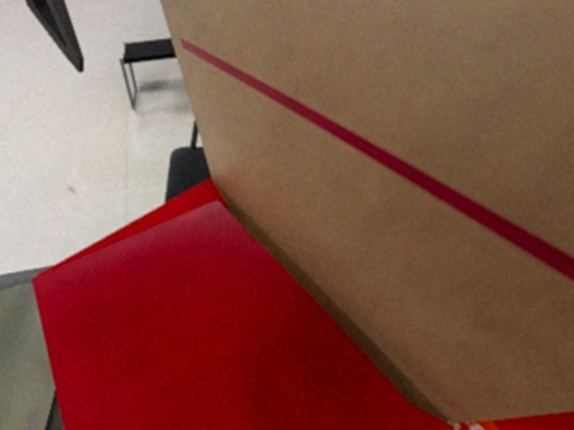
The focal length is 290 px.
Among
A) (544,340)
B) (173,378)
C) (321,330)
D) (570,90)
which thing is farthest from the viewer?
(321,330)

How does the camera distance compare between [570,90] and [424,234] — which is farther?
[424,234]

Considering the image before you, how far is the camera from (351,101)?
0.091 meters

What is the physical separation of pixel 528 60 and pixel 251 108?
0.101m

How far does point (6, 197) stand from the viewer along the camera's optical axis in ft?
4.264

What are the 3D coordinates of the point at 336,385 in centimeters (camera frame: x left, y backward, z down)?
(-2.1, -14.6, 8.6)

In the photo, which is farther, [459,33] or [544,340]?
[544,340]

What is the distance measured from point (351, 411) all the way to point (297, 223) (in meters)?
0.095

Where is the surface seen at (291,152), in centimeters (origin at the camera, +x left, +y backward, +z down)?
(0.1, -13.1, -2.7)

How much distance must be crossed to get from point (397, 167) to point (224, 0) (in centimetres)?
8.8

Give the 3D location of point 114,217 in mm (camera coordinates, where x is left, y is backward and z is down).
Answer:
(876, -1315, 17)

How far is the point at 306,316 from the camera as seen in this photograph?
0.558ft

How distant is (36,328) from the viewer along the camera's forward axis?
0.242 metres

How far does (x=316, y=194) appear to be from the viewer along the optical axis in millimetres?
133

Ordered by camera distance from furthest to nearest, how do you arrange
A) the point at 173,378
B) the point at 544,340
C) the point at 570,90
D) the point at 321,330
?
the point at 321,330 → the point at 173,378 → the point at 544,340 → the point at 570,90

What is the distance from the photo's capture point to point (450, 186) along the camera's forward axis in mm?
82

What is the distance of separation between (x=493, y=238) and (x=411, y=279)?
0.037 metres

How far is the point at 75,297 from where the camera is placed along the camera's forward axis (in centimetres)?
15.4

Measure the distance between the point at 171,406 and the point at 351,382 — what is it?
8.9 cm

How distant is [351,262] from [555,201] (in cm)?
8.1

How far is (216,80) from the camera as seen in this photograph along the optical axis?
0.149 meters

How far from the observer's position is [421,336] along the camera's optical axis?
127 mm

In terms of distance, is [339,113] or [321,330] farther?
[321,330]
